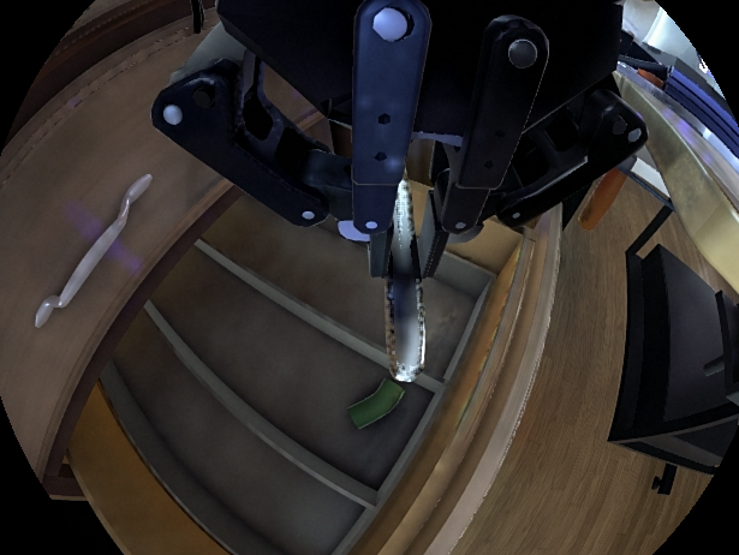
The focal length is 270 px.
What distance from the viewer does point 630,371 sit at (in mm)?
351

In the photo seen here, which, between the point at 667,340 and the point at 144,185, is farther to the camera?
the point at 667,340

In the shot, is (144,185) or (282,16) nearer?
(282,16)

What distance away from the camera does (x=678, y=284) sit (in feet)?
1.120

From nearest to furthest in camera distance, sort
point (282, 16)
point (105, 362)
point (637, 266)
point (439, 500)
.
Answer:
point (282, 16), point (439, 500), point (105, 362), point (637, 266)

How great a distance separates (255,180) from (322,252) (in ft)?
0.871

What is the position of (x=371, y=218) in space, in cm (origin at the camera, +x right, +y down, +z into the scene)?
(0.1, -1.7, 7.8)

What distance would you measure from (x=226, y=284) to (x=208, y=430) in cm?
17.7

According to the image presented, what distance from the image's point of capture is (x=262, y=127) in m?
0.065

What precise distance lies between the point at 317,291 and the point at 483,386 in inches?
8.13

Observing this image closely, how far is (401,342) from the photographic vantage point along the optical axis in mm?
104

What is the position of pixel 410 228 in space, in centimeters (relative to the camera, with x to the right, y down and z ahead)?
(1.9, -2.3, 12.7)

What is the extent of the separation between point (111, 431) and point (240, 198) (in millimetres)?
394

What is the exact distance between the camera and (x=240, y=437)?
215 millimetres

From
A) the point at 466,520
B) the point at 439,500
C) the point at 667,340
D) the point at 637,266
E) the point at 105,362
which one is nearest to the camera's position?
the point at 466,520

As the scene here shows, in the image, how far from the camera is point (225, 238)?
349mm

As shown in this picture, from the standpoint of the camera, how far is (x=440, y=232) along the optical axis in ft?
0.295

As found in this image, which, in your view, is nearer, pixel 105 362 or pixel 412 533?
pixel 412 533

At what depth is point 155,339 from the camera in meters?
0.271

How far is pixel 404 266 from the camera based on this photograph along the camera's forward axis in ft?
0.386

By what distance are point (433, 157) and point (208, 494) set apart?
33.2 cm

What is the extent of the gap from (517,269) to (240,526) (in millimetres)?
335

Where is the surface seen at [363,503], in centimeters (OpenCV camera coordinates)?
(-0.5, 16.3, 14.7)
